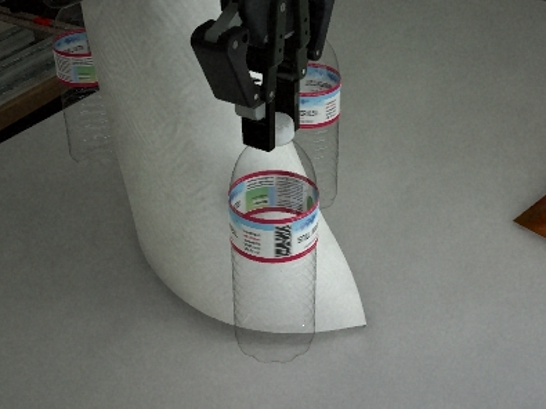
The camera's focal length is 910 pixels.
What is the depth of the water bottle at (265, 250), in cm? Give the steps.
Actual size ≈ 6.1 cm
Endpoints: (231, 250), (316, 250)
Size in the image = 316 - 231 = 85 px
Distance = focal length · actual size / size in the image = 910 · 6.1 / 85 = 65.3 cm
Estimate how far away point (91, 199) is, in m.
0.923
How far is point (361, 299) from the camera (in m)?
0.786
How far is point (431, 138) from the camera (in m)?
1.026
